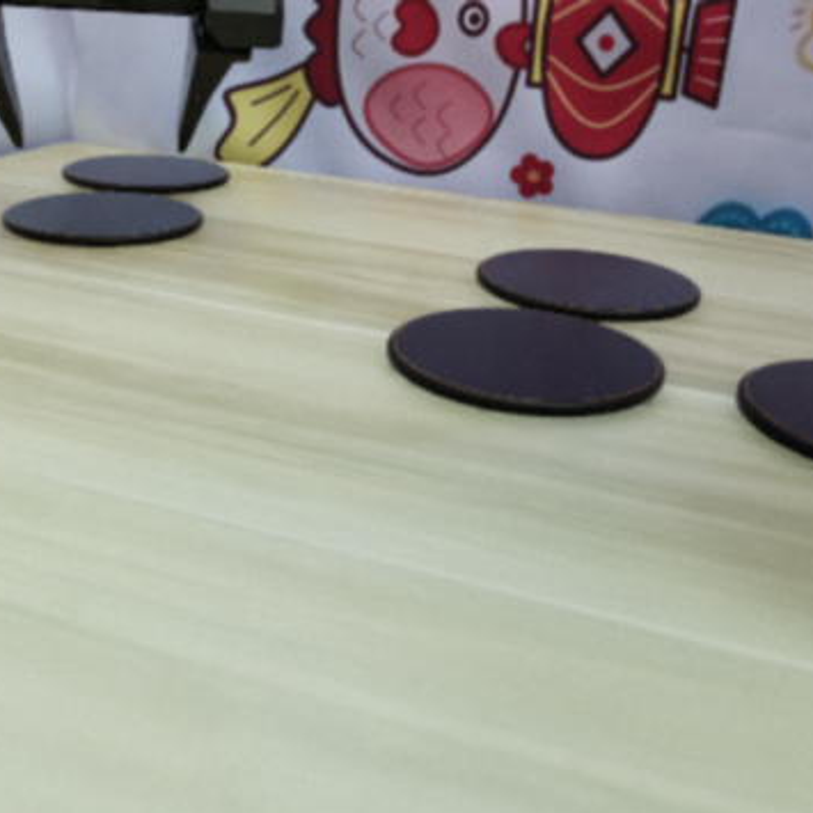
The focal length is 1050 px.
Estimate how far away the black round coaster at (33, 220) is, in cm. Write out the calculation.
Real span: about 10.9 cm
Edges: (2, 219), (203, 219)
Span in pixels = 203 - 2 = 201 px
Depth = focal length * real span / span in pixels = 1050 * 10.9 / 201 = 56.9 cm
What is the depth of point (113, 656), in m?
0.24
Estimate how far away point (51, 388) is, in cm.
37.9
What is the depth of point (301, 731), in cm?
22.1
